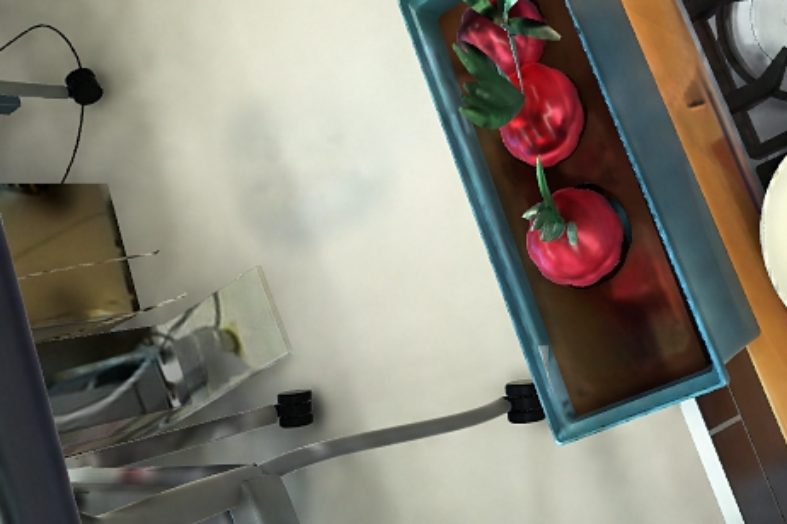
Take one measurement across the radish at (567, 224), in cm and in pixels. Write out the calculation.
Actual size ≈ 4.7 cm
Endpoints: (540, 268), (589, 190)
Apparent size = √((589 - 540)² + (268 - 190)²) = 92 px
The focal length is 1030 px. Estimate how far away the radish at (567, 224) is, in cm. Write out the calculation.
Distance = focal length × actual size / apparent size = 1030 × 4.7 / 92 = 52.6 cm
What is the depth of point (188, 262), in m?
1.759
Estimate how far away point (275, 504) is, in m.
1.052
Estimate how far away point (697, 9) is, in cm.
63.3
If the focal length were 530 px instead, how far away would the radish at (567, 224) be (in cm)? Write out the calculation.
Distance = focal length × actual size / apparent size = 530 × 4.7 / 92 = 27.1 cm
